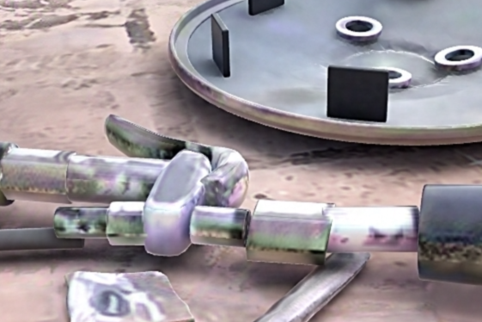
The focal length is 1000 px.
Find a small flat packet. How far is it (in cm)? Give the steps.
Location: (94, 302)
Edge pixels: (66, 306), (176, 293)
Size in the image = sqrt((176 - 66)^2 + (306 - 293)^2) = 111 px
Real size ≈ 3.5 cm
Depth = focal length * real size / size in the image = 1000 * 3.5 / 111 = 31.5 cm
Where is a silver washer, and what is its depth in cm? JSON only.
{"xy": [448, 65], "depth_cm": 45.9}
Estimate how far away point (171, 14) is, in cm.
56.1
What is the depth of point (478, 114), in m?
0.40
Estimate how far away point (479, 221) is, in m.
0.29
